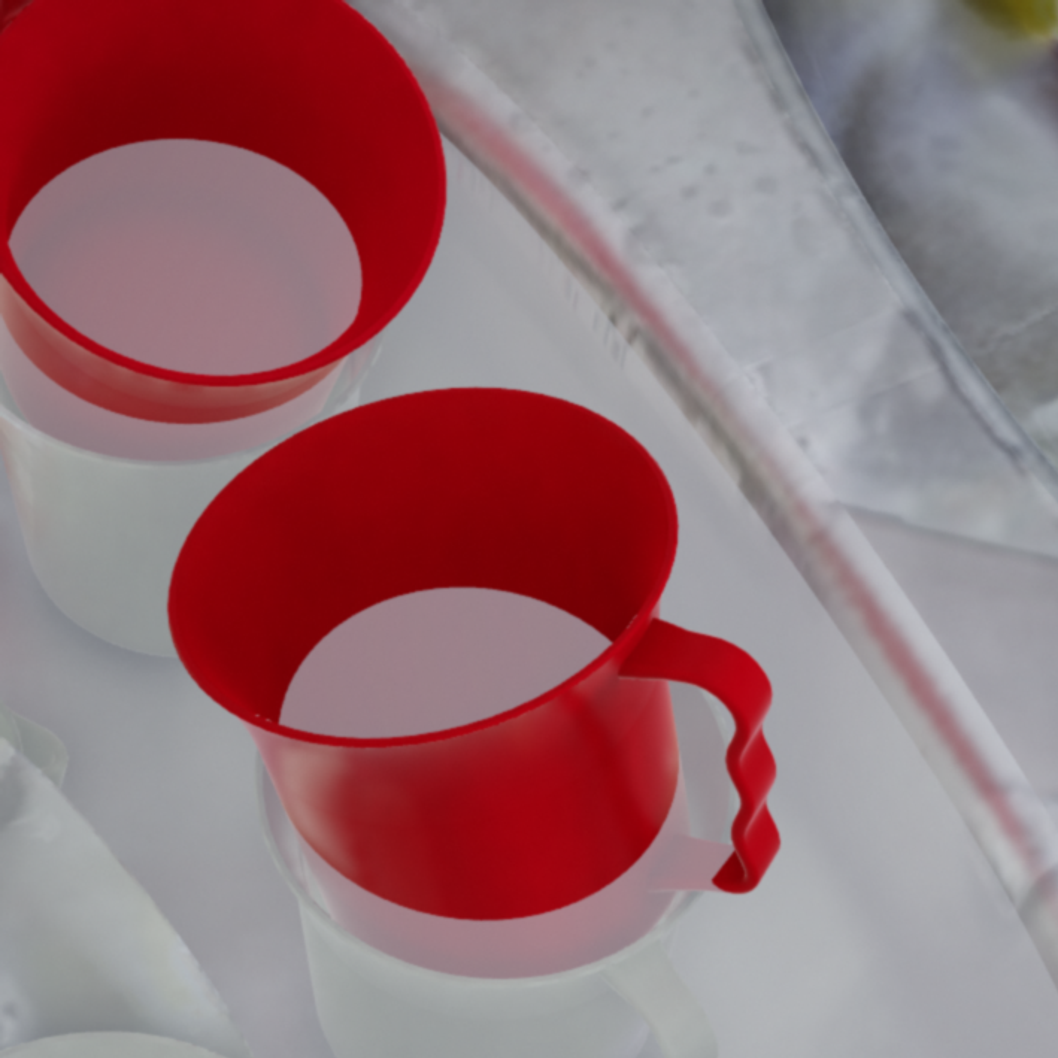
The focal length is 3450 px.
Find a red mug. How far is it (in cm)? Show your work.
Location: (432, 806)
Endpoints: (440, 389), (499, 920)
Size in pixels = sqrt((499 - 440)^2 + (920 - 389)^2) = 534 px
True size ≈ 9.8 cm
Distance from the camera = focal length * true size / size in pixels = 3450 * 9.8 / 534 = 63.3 cm
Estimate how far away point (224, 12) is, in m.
0.66
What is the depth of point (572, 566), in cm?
63.6
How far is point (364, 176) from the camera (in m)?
0.68
